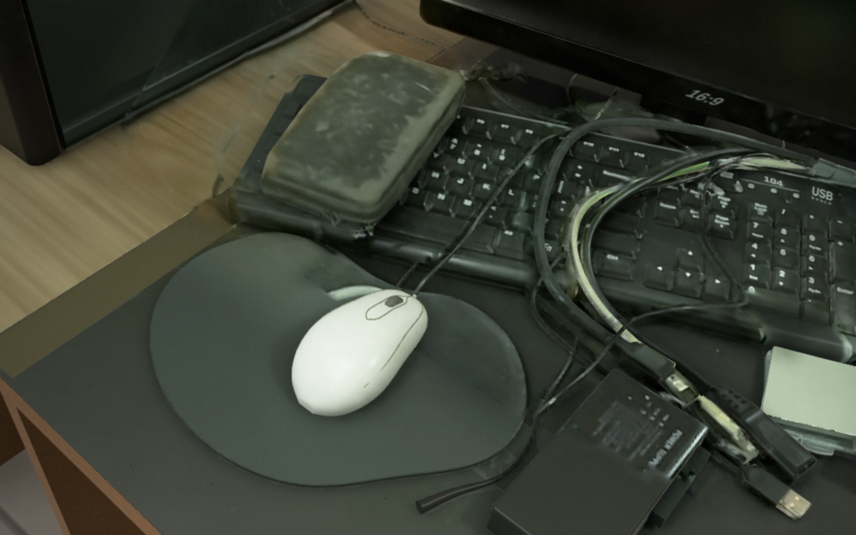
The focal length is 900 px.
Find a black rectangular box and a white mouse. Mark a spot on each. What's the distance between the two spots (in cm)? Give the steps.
Black rectangular box: at (604, 481), depth ≈ 47.8 cm
White mouse: at (368, 348), depth ≈ 51.1 cm
Gap in the image plane ≈ 14.5 cm
Depth gap = 51.1 - 47.8 = 3.3 cm
Total distance = sqrt(gap in the image plane^2 + depth gap^2) = sqrt(14.5^2 + 3.3^2) = 14.9 cm
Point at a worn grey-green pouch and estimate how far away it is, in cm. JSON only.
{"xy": [325, 162], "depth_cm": 60.4}
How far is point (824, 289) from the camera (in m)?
0.59
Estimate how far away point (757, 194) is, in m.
0.65
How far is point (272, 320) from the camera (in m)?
0.56
